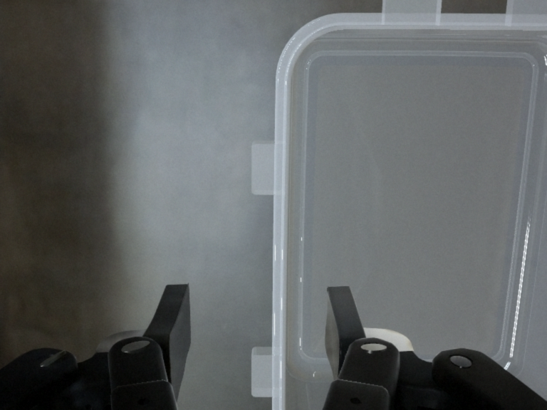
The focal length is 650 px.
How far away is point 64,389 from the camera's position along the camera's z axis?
14.3cm

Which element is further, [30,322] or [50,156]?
[30,322]

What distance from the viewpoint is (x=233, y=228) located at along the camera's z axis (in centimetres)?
29.7

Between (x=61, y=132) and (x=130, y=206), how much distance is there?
1.73 inches

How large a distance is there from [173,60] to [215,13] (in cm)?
2.6

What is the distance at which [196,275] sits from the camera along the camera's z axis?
303 millimetres

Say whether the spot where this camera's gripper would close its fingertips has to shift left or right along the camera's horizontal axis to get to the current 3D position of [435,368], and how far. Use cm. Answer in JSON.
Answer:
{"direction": "right", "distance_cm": 4.0}

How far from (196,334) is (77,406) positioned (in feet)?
0.552

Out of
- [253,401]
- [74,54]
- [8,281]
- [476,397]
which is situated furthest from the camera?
[253,401]

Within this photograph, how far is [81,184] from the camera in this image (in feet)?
0.943

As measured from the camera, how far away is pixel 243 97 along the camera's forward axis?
0.281 m

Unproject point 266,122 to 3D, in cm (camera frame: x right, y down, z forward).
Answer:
(-0.3, -3.6, 28.4)

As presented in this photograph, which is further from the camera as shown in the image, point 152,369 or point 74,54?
point 74,54

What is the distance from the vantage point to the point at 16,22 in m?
0.263

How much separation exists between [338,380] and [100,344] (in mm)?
64

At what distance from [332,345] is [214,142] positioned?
5.27 inches

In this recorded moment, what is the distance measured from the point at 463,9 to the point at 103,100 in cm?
15.7

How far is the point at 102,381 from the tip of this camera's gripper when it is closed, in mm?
64

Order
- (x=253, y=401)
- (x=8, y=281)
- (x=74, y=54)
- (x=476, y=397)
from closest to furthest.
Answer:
(x=476, y=397) → (x=74, y=54) → (x=8, y=281) → (x=253, y=401)

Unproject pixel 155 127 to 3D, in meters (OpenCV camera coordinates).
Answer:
(-0.051, -0.034, 0.283)

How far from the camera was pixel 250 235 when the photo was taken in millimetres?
298

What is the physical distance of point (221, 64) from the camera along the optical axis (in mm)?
277

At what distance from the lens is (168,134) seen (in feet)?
0.932

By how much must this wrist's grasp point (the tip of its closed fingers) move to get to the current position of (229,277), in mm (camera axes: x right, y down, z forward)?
(-16, 0, 105)

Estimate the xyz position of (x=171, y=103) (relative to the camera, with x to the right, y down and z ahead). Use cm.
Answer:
(-4.4, -4.4, 28.0)

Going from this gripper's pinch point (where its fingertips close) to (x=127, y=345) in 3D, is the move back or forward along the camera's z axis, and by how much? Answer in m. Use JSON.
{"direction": "back", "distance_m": 0.049}

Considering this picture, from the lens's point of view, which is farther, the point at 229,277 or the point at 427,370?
the point at 229,277
